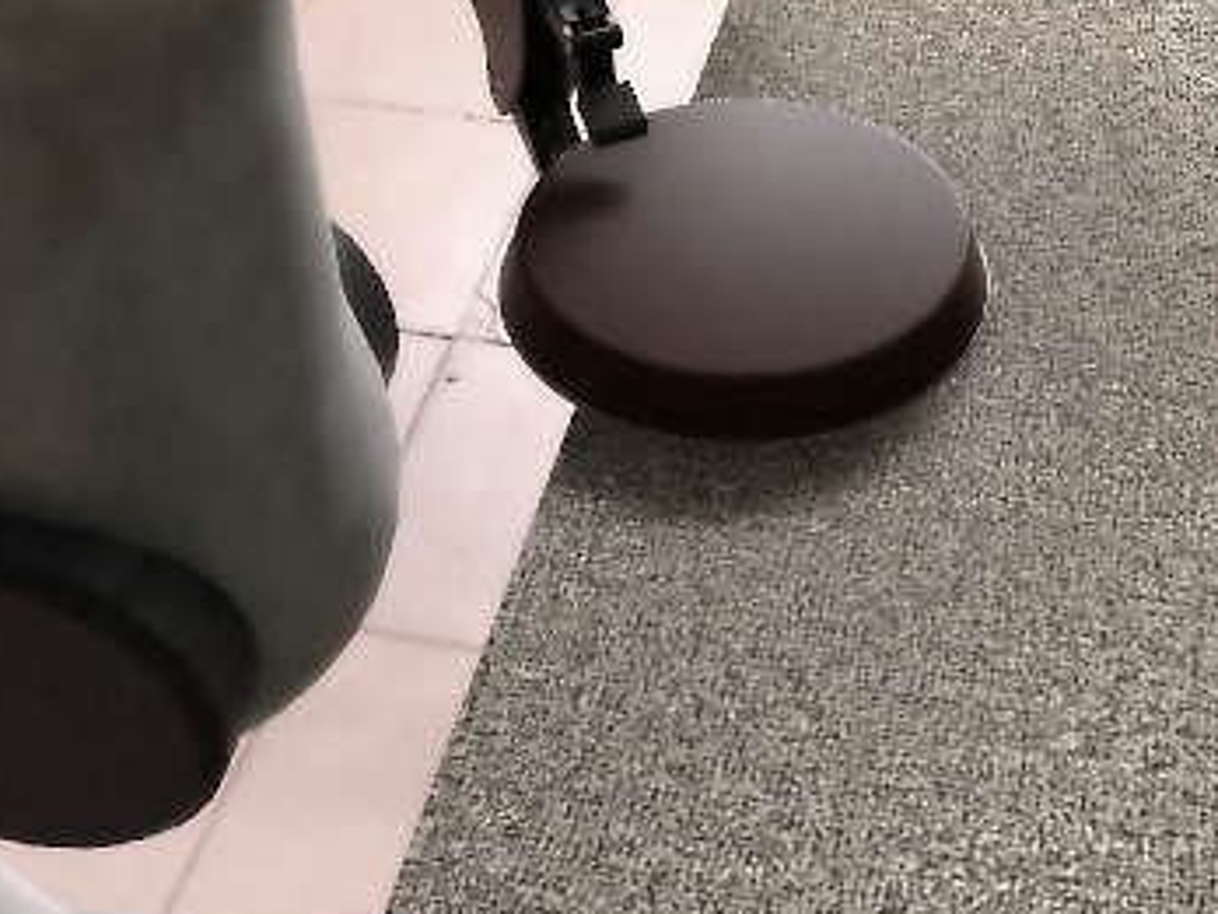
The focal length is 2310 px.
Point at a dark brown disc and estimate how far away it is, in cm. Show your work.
Pixel: (708, 218)
Edges: (500, 273), (989, 273)
Size in pixels = 989 − 500 = 489 px
True size ≈ 15.2 cm
Distance = focal length × true size / size in pixels = 2310 × 15.2 / 489 = 71.8 cm
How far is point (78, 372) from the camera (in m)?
0.488
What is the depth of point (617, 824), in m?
0.573
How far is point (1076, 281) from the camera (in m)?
0.742
